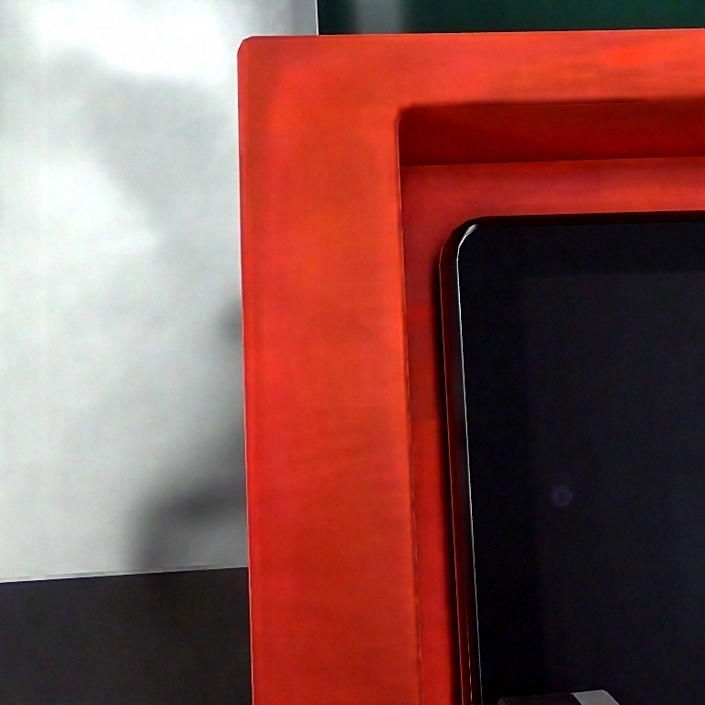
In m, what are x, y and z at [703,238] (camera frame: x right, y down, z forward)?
(0.060, -0.019, 0.097)

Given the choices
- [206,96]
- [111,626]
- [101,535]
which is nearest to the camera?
[101,535]

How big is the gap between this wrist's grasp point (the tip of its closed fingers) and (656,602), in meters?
0.053

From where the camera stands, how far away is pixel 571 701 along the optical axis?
75mm

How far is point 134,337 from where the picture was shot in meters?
0.290

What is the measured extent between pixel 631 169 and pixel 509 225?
0.032 meters

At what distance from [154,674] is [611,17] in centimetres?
92.0

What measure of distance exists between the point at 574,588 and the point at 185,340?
23.8 centimetres

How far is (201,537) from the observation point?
0.282 metres

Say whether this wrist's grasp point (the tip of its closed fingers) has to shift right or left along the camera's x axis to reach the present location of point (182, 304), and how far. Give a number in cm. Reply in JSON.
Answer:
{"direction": "left", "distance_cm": 8.7}

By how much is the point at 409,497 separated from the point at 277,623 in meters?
0.025

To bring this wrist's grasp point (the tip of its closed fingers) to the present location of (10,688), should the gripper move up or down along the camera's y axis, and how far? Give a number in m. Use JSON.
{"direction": "down", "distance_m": 0.411}

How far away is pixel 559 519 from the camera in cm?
9.2

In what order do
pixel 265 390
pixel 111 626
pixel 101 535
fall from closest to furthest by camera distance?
pixel 265 390 → pixel 101 535 → pixel 111 626

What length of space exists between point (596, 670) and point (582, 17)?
0.123m

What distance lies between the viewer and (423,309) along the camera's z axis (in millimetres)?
104

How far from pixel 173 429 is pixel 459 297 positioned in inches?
8.89

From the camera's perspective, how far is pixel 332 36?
0.086m

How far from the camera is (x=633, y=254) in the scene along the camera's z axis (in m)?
0.096

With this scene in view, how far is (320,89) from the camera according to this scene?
0.085 meters

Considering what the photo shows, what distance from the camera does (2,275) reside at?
0.291 meters

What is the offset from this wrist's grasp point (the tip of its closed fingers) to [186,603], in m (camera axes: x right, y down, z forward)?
(-0.235, 0.301, 0.729)

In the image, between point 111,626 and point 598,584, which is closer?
point 598,584

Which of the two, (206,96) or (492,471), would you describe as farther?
(206,96)

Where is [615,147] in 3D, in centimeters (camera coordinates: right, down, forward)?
(4.8, -3.7, 10.3)

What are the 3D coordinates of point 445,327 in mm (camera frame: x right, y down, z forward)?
(16, -4, 96)

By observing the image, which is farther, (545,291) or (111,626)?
(111,626)
